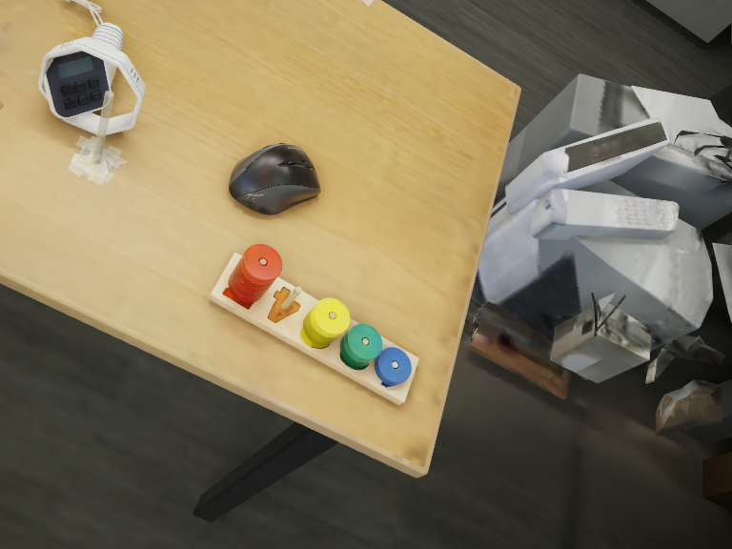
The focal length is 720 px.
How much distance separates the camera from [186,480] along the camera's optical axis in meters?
1.330

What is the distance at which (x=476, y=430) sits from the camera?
1.652 metres

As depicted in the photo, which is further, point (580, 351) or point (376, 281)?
point (580, 351)

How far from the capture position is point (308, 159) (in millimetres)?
785

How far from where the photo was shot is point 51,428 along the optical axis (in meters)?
1.272

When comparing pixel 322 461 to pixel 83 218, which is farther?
pixel 322 461

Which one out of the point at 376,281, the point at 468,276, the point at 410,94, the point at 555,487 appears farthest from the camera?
the point at 555,487

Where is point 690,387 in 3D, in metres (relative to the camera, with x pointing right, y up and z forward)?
(0.751, -0.261, 1.677)

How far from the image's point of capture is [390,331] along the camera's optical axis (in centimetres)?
76.0

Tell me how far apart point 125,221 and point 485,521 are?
115.6 cm

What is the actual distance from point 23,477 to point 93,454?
0.116m

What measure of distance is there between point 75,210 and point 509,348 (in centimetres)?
123.5

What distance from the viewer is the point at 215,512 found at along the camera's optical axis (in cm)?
122.8

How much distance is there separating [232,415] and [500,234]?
0.701 metres

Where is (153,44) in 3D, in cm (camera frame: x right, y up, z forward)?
(-23.2, 25.2, 79.4)

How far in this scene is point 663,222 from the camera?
5.270ft

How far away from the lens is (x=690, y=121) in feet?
5.846
